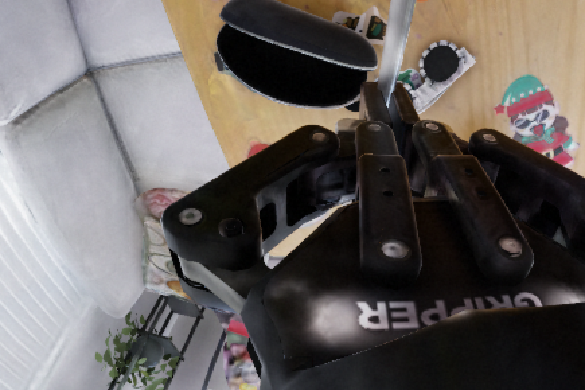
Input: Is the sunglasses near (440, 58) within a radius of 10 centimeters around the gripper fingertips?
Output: no
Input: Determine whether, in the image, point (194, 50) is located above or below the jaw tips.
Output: above
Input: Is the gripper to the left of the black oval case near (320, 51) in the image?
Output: no
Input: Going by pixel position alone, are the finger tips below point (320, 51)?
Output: yes
